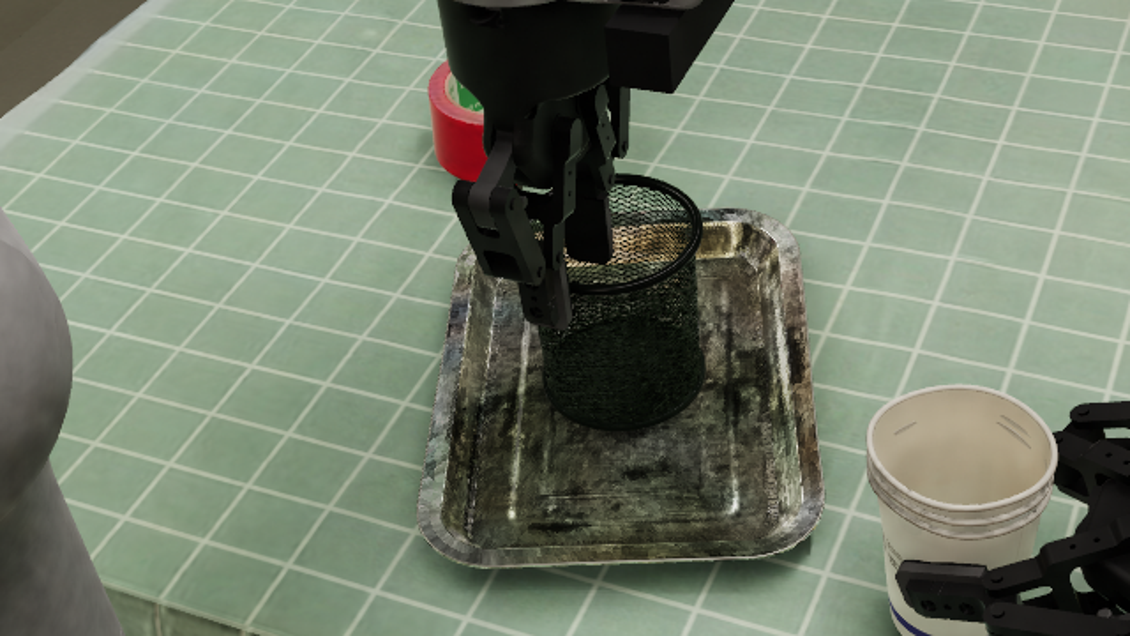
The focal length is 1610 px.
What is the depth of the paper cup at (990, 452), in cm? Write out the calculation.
Physical size ~ 7.3 cm
Edges: (868, 452), (1057, 452)
Apparent size = 1057 - 868 = 189 px
Distance from the camera = focal length * physical size / apparent size = 1610 * 7.3 / 189 = 62.2 cm
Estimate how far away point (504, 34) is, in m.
0.62
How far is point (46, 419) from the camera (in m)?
0.36
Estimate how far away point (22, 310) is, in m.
0.35
